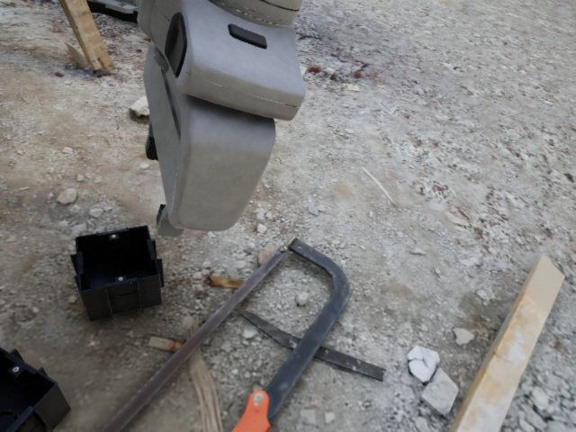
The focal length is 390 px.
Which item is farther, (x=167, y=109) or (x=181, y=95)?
(x=167, y=109)

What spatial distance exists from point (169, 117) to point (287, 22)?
92 millimetres

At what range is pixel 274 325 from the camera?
380 mm

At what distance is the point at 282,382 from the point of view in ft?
1.075

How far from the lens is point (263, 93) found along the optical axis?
193 millimetres

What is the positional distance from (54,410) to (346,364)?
0.235 meters

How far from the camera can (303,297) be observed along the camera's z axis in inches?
15.91

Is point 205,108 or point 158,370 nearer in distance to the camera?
point 205,108

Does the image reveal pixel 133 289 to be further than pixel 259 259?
No

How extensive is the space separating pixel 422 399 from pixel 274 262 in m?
0.190

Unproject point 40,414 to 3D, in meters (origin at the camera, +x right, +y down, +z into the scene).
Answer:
(-0.164, 0.131, 0.260)

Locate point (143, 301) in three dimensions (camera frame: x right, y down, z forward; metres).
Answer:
(-0.134, 0.079, 0.364)

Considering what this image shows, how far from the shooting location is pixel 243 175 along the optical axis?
21.3 centimetres

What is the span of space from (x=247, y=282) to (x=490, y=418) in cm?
24.2

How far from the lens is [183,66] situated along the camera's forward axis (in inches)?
7.18

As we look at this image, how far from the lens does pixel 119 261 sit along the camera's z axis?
402 millimetres

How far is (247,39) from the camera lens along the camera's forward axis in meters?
0.197
